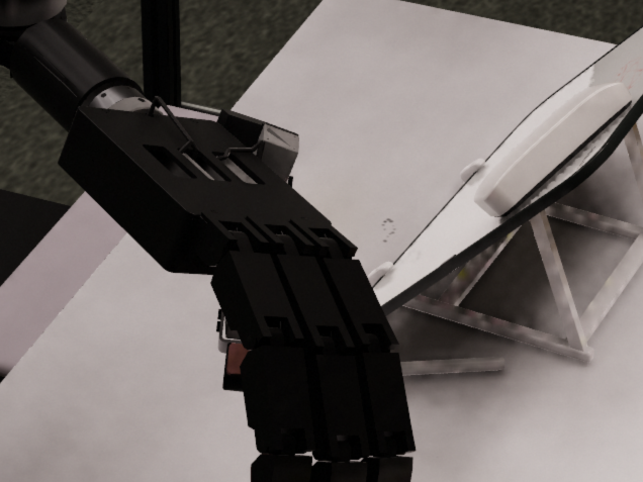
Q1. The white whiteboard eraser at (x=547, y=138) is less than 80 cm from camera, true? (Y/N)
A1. N

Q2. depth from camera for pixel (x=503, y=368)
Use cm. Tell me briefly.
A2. Roughly 175 cm from the viewpoint.

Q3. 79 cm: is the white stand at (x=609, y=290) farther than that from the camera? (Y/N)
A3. Y

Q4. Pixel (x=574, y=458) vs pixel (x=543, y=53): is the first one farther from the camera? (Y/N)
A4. N

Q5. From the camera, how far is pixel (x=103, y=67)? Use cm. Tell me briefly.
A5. Somewhere near 144 cm.

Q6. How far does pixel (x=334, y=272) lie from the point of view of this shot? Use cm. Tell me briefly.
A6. 132 cm.

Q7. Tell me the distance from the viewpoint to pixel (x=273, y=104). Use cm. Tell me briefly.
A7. Around 206 cm.

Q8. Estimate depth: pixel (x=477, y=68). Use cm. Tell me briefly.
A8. Close to 212 cm.

